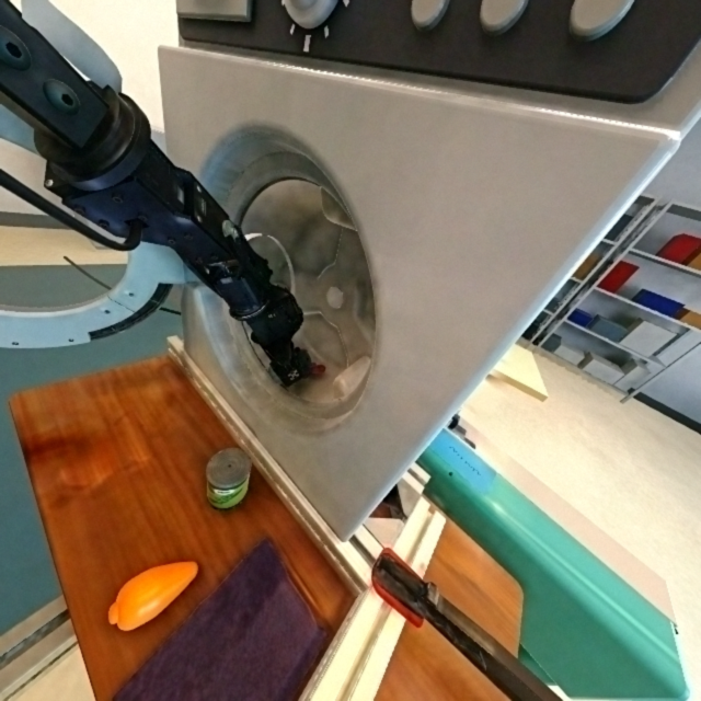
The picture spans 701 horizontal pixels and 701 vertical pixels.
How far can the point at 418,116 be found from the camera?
106mm

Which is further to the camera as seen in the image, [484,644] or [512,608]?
[512,608]

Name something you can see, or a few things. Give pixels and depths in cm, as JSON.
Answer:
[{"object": "orange carrot", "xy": [130, 604], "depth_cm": 18.5}, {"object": "green can", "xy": [220, 493], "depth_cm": 25.1}]

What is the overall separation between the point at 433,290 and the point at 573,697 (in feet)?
1.83

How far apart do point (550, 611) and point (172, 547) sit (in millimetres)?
445

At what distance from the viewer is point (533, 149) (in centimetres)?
8.7

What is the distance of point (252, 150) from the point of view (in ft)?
0.65

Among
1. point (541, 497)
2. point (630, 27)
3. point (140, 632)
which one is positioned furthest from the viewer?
point (541, 497)

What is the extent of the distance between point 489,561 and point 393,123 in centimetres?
46.0

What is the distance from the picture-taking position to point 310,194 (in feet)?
0.83

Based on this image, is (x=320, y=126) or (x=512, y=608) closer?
(x=320, y=126)

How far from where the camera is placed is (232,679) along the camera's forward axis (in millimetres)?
188

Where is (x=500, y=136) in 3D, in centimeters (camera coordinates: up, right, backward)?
(8.0, 5.6, -9.2)

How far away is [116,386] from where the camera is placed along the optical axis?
0.35 m

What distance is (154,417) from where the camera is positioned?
13.09 inches

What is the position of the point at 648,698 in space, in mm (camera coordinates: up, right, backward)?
(-362, 311, -255)

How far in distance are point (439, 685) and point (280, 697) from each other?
14.4 cm

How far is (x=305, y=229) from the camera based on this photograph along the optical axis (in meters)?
0.32
